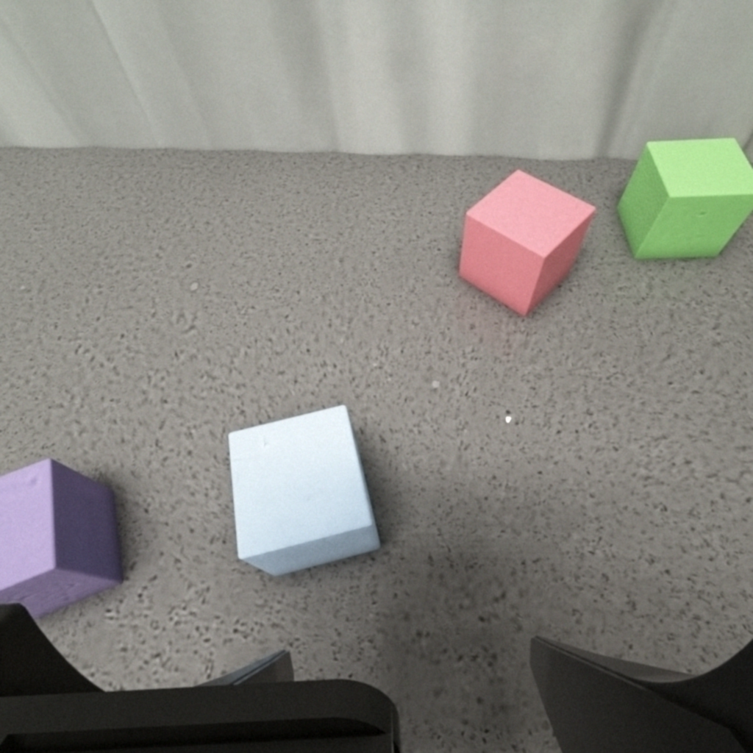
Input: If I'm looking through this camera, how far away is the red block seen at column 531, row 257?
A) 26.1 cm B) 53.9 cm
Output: A) 26.1 cm
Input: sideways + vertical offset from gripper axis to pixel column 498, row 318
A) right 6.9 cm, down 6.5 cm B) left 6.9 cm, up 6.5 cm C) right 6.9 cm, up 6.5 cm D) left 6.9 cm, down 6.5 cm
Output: C) right 6.9 cm, up 6.5 cm
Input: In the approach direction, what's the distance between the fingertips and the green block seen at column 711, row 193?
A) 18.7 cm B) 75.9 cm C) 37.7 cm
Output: A) 18.7 cm
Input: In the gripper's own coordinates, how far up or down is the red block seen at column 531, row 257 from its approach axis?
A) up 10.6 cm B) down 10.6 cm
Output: A) up 10.6 cm
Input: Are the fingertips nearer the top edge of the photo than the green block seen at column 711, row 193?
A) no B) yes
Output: A) no
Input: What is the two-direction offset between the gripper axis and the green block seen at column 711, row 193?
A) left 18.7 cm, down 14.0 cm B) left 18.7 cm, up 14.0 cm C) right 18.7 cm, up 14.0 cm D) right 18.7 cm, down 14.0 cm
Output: C) right 18.7 cm, up 14.0 cm
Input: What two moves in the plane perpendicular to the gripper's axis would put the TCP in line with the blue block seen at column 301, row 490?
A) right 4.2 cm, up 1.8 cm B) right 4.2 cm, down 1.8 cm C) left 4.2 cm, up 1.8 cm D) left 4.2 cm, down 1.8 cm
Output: C) left 4.2 cm, up 1.8 cm
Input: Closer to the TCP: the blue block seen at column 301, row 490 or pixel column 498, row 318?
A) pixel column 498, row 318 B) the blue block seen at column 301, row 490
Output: B) the blue block seen at column 301, row 490
